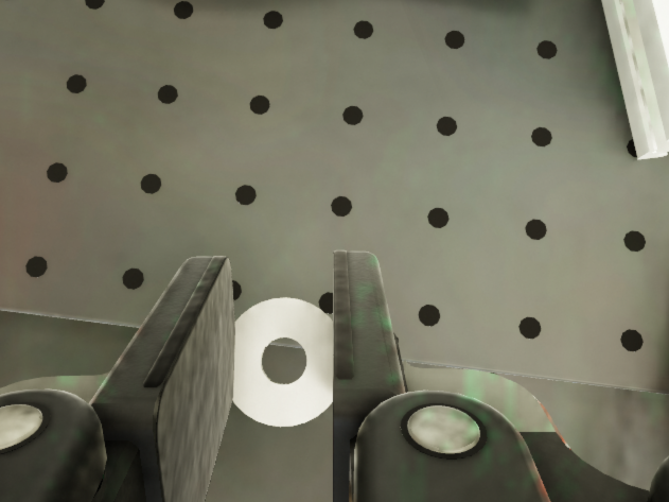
Say whether pixel (229, 122) sits closer to the lens than the washer at (271, 396) does. Answer in JSON. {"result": false}
Give the depth of pixel (546, 173) relative to the camera. [cm] Answer in JSON. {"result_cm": 15}
From the camera's point of view, is pixel (584, 182) more than 20 centimeters away? Answer in JSON. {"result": false}
Calculate the distance from the washer at (271, 396) to pixel (435, 160). [cm] Answer in JSON. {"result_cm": 9}
